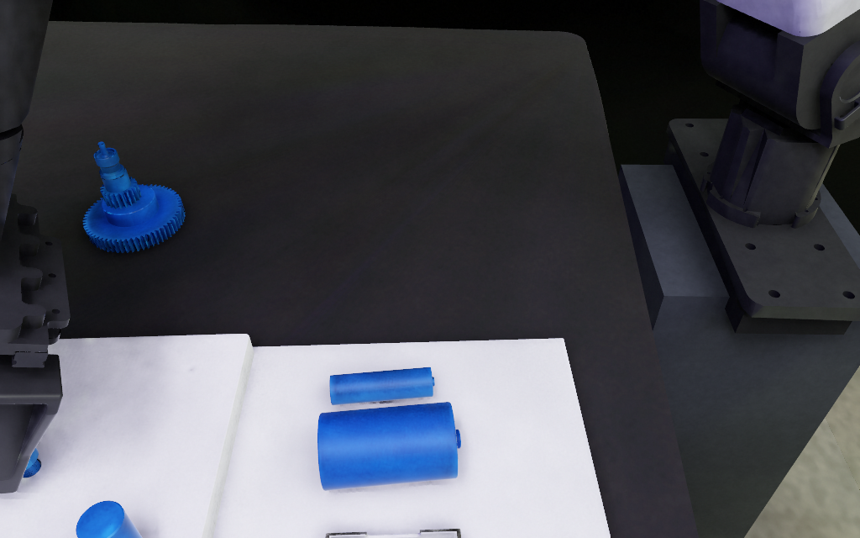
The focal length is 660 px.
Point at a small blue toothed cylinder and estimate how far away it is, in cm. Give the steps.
Location: (122, 192)
Endpoints: (103, 196), (137, 183)
Apparent span = √((137 - 103)² + (196 - 183)²) = 36 px
True span ≈ 2.2 cm
Distance = focal length × true span / apparent span = 660 × 2.2 / 36 = 40.3 cm
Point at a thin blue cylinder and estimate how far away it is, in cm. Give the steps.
Location: (364, 382)
Endpoints: (330, 390), (435, 381)
Apparent span = √((435 - 330)² + (390 - 381)²) = 105 px
True span ≈ 5.1 cm
Distance = focal length × true span / apparent span = 660 × 5.1 / 105 = 32.1 cm
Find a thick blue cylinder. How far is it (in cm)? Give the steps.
Location: (377, 437)
Endpoints: (317, 452), (460, 439)
Apparent span = √((460 - 317)² + (452 - 439)²) = 144 px
True span ≈ 6.0 cm
Distance = focal length × true span / apparent span = 660 × 6.0 / 144 = 27.5 cm
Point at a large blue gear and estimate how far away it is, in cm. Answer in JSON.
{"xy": [105, 221], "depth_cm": 43.0}
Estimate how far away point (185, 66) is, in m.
0.62
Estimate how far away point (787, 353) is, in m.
0.42
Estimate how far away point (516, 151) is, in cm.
50.5
